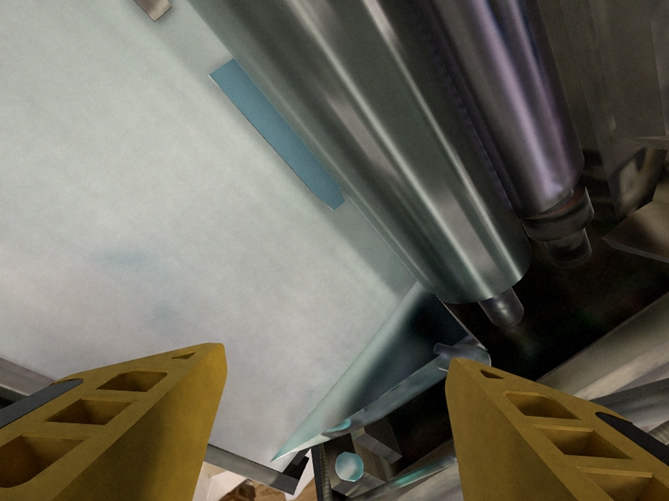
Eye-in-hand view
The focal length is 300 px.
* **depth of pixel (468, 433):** 7.7 cm
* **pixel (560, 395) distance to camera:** 6.9 cm
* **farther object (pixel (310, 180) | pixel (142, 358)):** pixel (310, 180)
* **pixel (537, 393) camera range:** 7.0 cm
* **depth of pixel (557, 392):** 7.1 cm
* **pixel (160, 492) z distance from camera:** 6.1 cm
